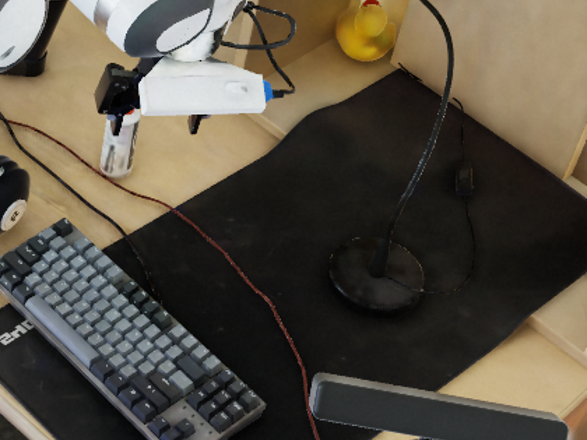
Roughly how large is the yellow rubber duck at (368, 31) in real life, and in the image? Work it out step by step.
Real size: about 7.5 cm
Endpoints: (343, 50), (387, 19)
Apparent size = sqrt((387 - 343)^2 + (50 - 19)^2) = 54 px
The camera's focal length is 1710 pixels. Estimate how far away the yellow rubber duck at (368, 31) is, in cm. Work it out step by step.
Depth = focal length * real size / apparent size = 1710 * 7.5 / 54 = 237.5 cm
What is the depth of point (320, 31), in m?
2.387
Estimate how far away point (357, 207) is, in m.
2.199
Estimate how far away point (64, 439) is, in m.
1.893
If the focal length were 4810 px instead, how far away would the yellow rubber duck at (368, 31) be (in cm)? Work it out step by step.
Depth = focal length * real size / apparent size = 4810 * 7.5 / 54 = 668.1 cm
